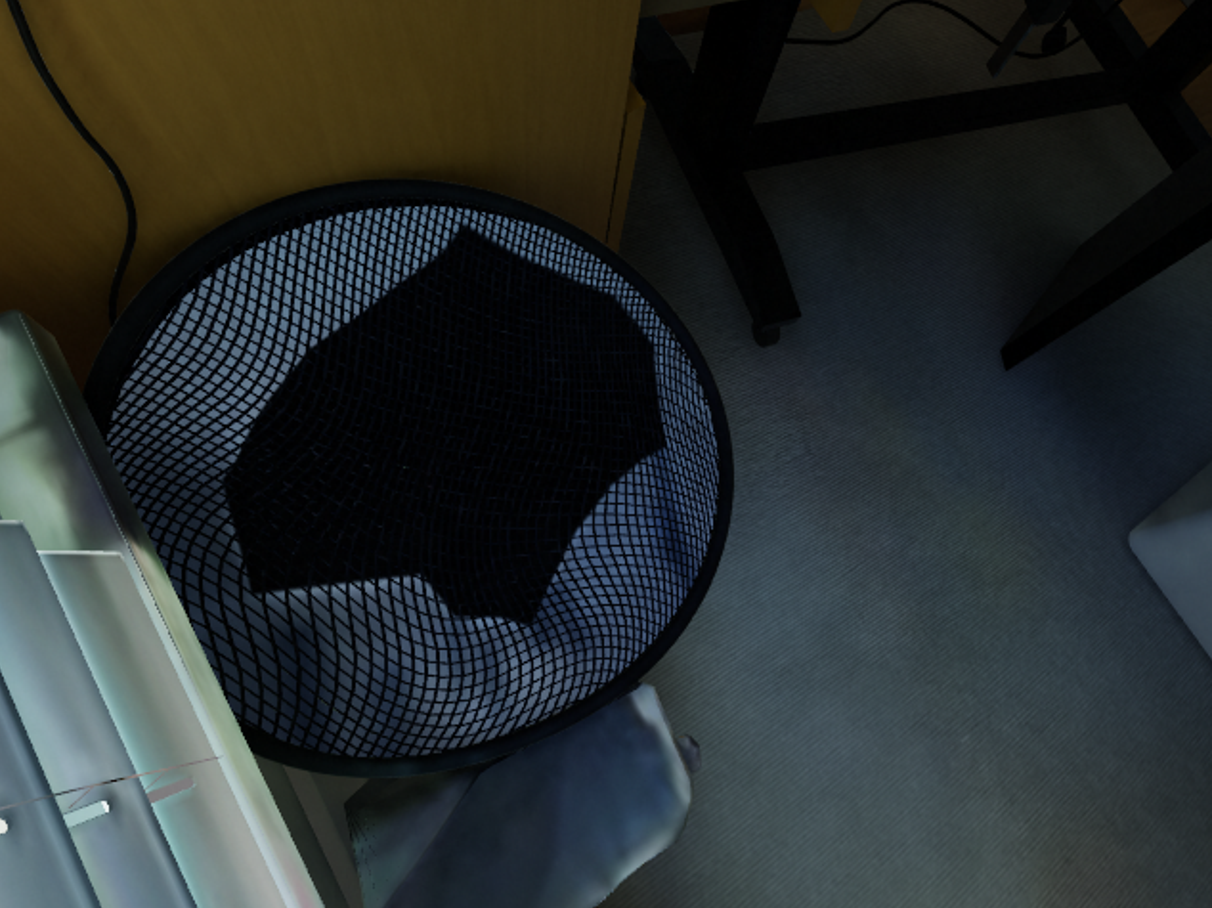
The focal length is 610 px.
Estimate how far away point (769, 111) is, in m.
1.201
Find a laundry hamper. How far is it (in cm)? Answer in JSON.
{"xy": [136, 322], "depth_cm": 35.2}
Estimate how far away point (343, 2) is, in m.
0.310
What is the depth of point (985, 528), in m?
1.027
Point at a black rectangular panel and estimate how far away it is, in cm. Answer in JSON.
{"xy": [1075, 293], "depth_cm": 101.7}
